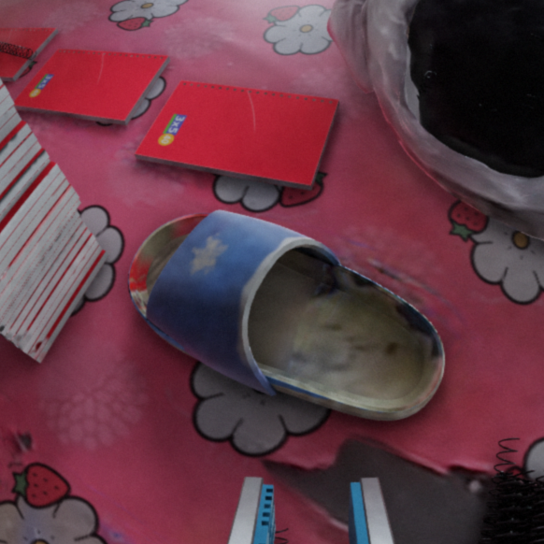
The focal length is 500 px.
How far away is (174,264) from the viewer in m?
0.24

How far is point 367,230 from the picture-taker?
11.37 inches

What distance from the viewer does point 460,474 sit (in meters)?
0.22

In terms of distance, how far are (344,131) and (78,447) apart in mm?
260

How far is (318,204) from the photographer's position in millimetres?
302

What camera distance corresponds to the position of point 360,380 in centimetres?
23.6

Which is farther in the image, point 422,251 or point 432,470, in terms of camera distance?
point 422,251

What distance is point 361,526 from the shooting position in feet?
0.41

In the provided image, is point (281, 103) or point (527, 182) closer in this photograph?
point (527, 182)

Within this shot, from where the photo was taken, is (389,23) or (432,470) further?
(389,23)

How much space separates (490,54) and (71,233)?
264mm

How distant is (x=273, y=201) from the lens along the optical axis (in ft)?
1.01

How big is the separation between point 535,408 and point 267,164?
0.22 meters

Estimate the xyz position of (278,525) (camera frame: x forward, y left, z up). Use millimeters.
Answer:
(219, -1, -122)

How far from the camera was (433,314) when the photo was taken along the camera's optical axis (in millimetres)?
259

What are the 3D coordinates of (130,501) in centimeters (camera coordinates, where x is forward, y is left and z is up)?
(23.1, 7.2, -11.9)

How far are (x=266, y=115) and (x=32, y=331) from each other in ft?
0.69
